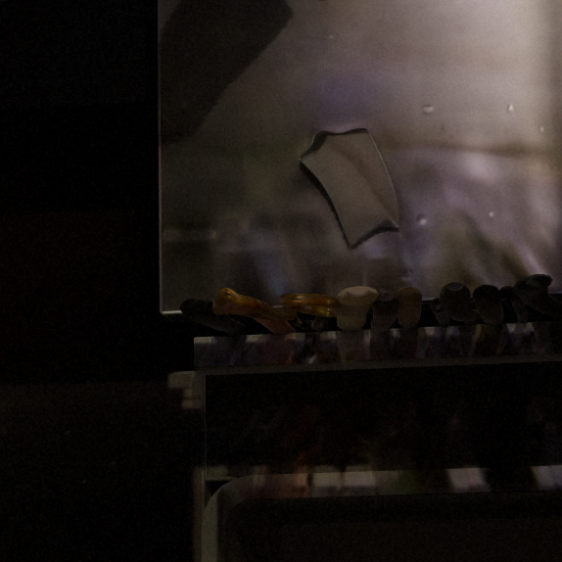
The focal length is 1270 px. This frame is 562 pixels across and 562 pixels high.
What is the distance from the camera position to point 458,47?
118.7 cm

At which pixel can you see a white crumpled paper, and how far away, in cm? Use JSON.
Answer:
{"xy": [360, 185], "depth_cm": 116.5}

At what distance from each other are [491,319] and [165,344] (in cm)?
92.5

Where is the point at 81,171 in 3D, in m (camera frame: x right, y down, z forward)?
(-0.312, -0.170, 2.022)

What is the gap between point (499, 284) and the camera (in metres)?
1.137

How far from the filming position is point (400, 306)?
3.508 feet

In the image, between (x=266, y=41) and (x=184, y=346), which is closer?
(x=266, y=41)

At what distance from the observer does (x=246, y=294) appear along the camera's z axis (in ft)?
3.847

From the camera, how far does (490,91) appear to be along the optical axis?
3.850 ft

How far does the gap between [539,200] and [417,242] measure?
116 millimetres

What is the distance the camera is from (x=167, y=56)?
123.2 cm

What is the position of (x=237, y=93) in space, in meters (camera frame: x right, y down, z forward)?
(-0.041, -0.176, 1.213)

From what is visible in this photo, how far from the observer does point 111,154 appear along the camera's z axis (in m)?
2.020

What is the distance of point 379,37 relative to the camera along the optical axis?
3.941 ft

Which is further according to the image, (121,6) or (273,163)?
(121,6)

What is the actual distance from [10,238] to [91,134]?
0.241 metres

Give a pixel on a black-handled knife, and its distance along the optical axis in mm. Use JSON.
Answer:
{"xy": [457, 292], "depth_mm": 1012}

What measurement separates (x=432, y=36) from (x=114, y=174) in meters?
0.914

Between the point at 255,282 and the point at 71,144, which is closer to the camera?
the point at 255,282

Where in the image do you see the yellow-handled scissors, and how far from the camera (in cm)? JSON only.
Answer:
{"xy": [307, 303], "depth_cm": 103.3}
